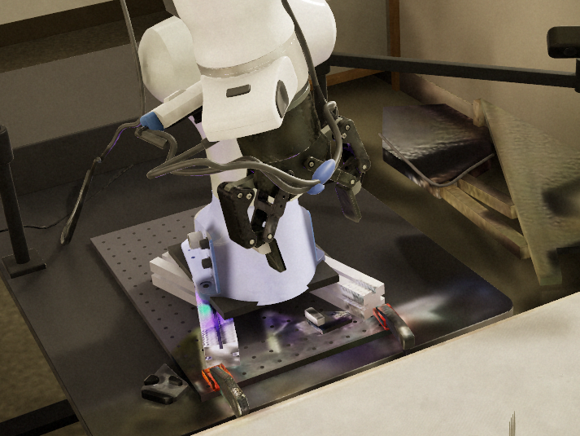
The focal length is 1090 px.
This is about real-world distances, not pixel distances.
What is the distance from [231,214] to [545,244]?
1.917m

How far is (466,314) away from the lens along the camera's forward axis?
58.30 inches

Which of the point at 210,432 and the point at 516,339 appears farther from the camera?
the point at 516,339

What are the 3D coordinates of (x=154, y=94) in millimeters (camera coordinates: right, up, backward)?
(-160, 146, -1293)

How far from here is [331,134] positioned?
1.006 m

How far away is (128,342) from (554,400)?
56.7cm

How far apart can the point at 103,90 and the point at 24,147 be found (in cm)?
24.8

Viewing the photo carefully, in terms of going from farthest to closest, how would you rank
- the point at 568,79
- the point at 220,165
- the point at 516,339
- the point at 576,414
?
1. the point at 568,79
2. the point at 516,339
3. the point at 576,414
4. the point at 220,165

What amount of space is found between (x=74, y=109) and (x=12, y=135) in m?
0.134

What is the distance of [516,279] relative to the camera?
2891 millimetres

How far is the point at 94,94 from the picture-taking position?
6.686 feet

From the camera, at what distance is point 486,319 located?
1.469 meters

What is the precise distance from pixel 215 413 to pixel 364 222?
1.629 feet

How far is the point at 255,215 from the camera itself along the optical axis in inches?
39.44

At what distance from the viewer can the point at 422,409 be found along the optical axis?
128.3cm

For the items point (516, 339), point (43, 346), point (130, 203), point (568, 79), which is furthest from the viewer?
point (130, 203)

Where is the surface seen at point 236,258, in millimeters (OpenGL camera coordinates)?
(-70, -53, -1421)

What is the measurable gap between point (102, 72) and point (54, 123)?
0.238 meters

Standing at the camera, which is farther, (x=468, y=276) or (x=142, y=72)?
(x=468, y=276)

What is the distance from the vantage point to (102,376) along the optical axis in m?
1.419

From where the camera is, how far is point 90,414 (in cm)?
135.1

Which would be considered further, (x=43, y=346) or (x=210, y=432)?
(x=43, y=346)

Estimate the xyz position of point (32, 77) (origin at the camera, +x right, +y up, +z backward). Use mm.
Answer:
(-504, 273, -2136)
